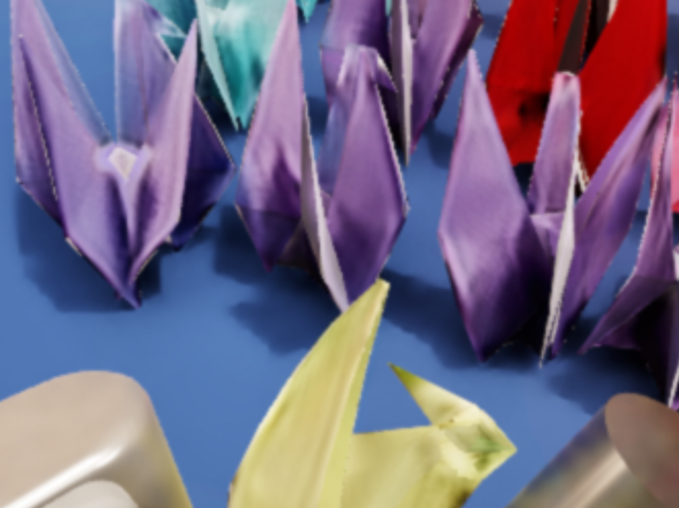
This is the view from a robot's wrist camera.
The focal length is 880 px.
distance from the spot at pixel <630, 459> to the spot at pixel <493, 199>? In cm, please. Number only.
10.6
What is the distance between the camera and the spot at pixel <587, 193>? In cm, please. Number only.
17.2
How far off is the spot at pixel <493, 199> from whoever took this picture? In cm, please. Number only.
16.5
Give the depth of the spot at pixel <183, 474> relative to the camera. In cm, please. Number only.
17.5
I need to know which of the spot at pixel <624, 201> and the spot at pixel <630, 459> is farther from the camera.
spot at pixel <624, 201>
I'd like the distance from the camera to the spot at pixel <146, 101>. In cm, please. Number only.
18.1
